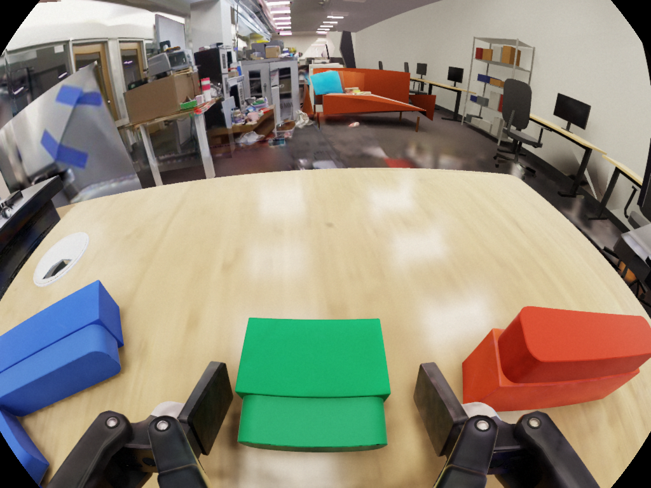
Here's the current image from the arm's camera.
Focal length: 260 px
What is the distance between the camera and the green building block at <332, 365>?
Options: 99 mm | 213 mm
Answer: 99 mm
What is the distance between the camera and the red building block at <520, 373>?
Options: 104 mm | 205 mm | 74 mm | 146 mm
Answer: 74 mm
What is the distance between the camera and the point at <290, 485>?
Options: 28 mm | 17 mm | 79 mm | 47 mm
Answer: 79 mm
What is the distance between the camera and the grommet cap at <70, 248>?
Options: 109 mm | 196 mm | 351 mm
Answer: 196 mm
What is the distance between the camera and the long blue building block at <49, 342>?
Options: 141 mm | 85 mm
Answer: 85 mm
What is the distance between the camera and the point at <274, 229>?
Options: 123 mm | 746 mm | 409 mm | 225 mm
Answer: 225 mm
